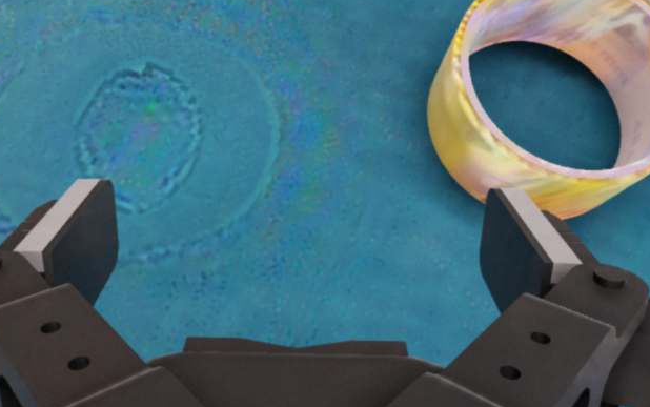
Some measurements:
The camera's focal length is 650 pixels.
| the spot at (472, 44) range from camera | 27.8 centimeters |
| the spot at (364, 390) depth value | 8.3 centimeters |
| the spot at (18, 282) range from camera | 10.0 centimeters |
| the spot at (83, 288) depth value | 12.9 centimeters |
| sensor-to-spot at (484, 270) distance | 15.2 centimeters |
